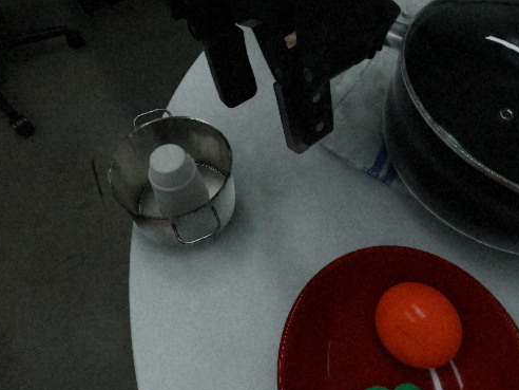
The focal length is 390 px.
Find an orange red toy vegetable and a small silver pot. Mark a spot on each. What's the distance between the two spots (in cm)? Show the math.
Orange red toy vegetable: pixel (425, 340), depth ≈ 24.8 cm
Small silver pot: pixel (184, 132), depth ≈ 33.7 cm
Offset across the image ≈ 22.6 cm
Depth offset = 33.7 − 24.8 = 8.9 cm
Straight-line distance = √(offset across the image² + depth offset²) = √(22.6² + 8.9²) = 24.3 cm
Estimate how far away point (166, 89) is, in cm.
136.4
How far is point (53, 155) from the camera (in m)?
1.189
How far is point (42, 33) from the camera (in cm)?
135.4
